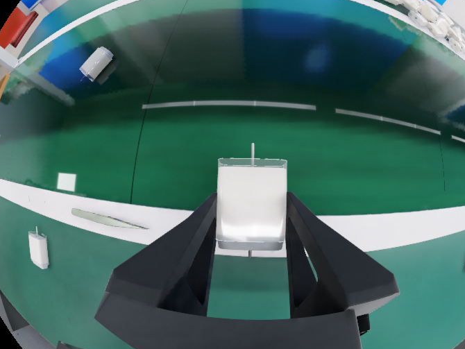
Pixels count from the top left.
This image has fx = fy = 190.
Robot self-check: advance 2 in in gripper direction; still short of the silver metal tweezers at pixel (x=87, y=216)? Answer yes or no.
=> No
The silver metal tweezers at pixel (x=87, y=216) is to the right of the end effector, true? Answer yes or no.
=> No
